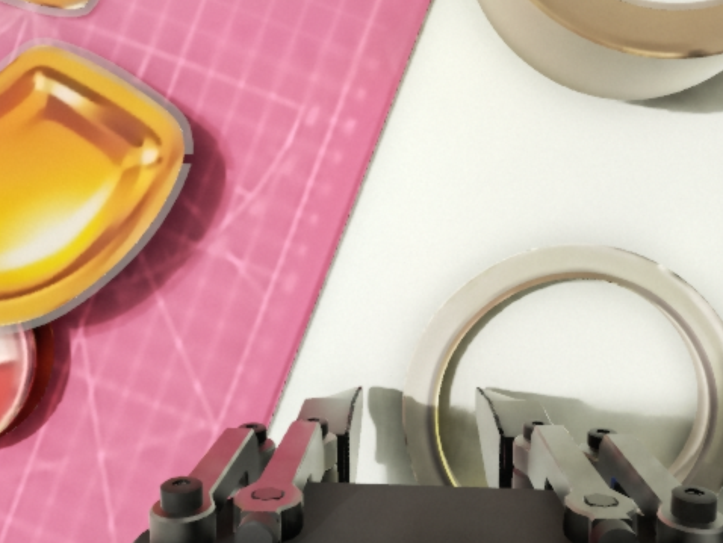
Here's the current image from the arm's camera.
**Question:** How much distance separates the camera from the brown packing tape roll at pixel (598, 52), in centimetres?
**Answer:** 19.8

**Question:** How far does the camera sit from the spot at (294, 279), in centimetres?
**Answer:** 24.3

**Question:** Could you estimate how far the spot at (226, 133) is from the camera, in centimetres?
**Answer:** 24.4

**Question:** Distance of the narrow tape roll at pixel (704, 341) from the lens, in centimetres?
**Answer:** 22.9

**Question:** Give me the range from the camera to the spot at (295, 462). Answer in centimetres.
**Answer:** 14.1

